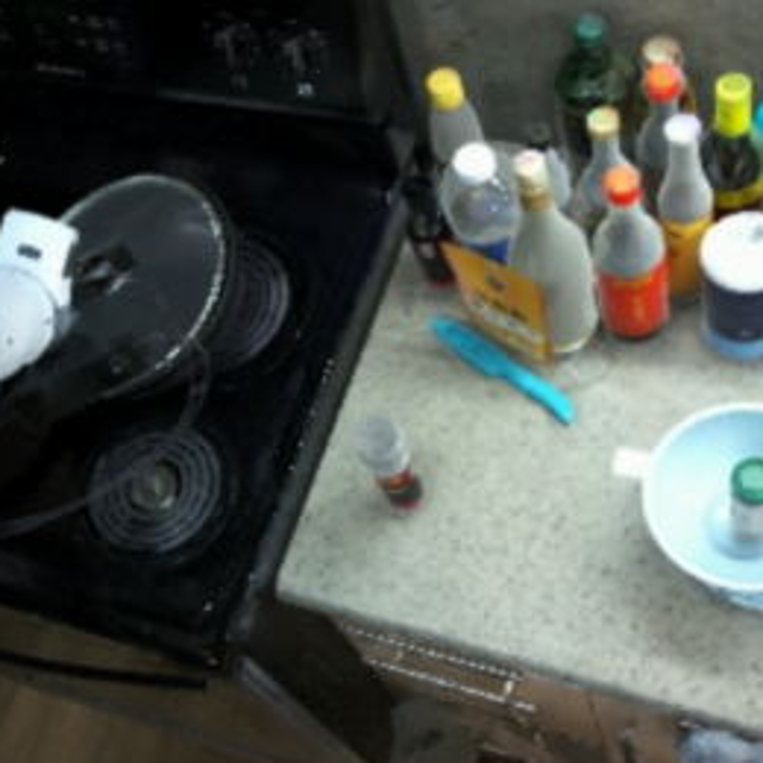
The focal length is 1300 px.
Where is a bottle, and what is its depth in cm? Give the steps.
Position in the image: (620, 297)
Edge pixels: (596, 272), (665, 268)
Size in pixels = √((665 − 596)² + (272 − 268)²) = 69 px
Real size ≈ 6.6 cm
Depth = focal length × real size / size in pixels = 1300 × 6.6 / 69 = 124.3 cm
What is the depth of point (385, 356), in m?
1.446
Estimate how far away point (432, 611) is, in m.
1.303
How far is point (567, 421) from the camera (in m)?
1.340
